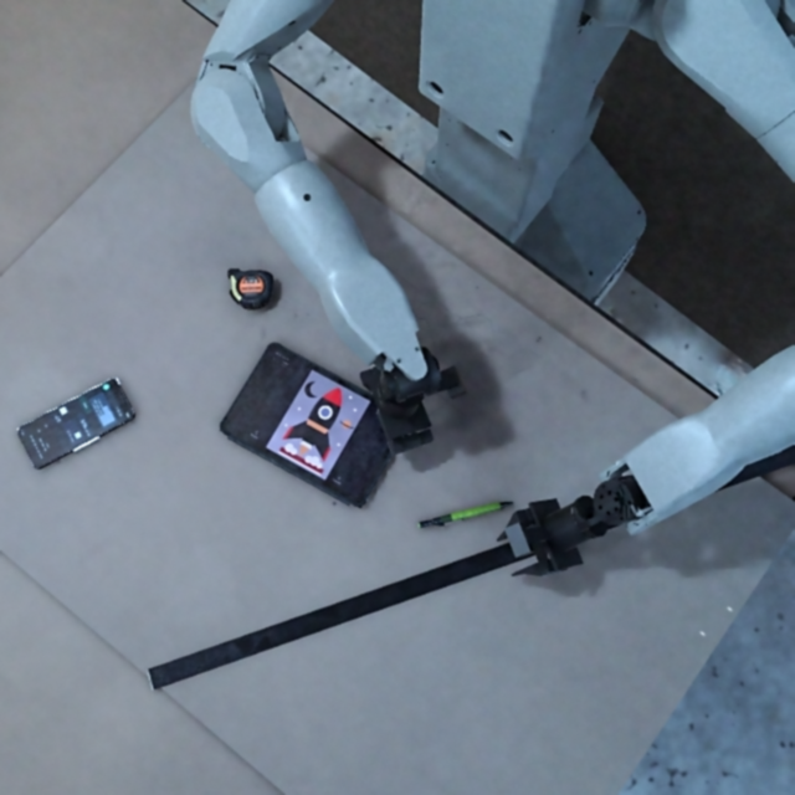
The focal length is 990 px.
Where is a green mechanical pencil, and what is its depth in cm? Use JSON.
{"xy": [444, 518], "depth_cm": 150.9}
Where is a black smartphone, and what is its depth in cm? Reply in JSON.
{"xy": [107, 398], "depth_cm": 155.5}
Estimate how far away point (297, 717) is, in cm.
144.7
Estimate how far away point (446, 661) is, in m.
1.467
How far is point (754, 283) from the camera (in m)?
2.234
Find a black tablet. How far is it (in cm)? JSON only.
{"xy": [317, 406], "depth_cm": 155.0}
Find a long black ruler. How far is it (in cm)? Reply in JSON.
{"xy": [220, 656], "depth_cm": 146.5}
